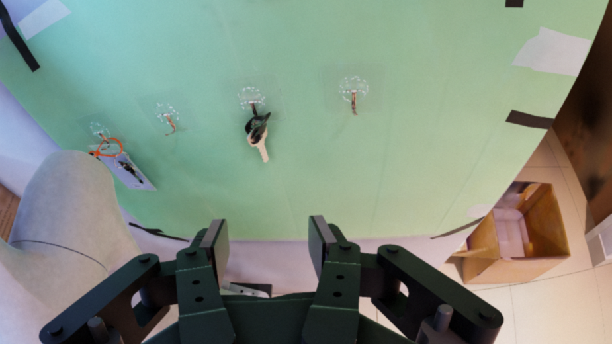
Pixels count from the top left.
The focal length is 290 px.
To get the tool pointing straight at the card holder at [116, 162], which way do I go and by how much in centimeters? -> Shift 20.7 centimetres left and 0.6 centimetres up.
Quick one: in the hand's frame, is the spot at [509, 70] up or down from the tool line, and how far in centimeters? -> Roughly 12.1 centimetres up.
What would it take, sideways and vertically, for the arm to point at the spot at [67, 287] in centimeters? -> Jog 16.0 centimetres left and 5.7 centimetres down.
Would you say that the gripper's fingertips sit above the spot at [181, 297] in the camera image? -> Yes.
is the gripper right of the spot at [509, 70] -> no
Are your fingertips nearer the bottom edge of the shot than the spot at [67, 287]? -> No.
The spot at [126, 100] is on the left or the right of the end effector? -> Left!
